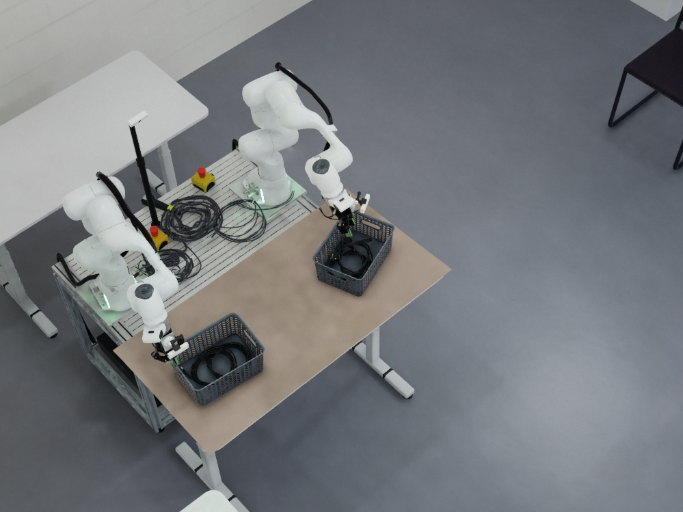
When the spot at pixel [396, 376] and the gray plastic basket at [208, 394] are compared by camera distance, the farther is the spot at pixel [396, 376].
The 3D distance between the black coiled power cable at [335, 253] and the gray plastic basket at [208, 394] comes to 79 centimeters.
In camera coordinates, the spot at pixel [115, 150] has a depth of 489 centimeters.
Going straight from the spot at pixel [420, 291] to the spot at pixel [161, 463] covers 147 centimeters.
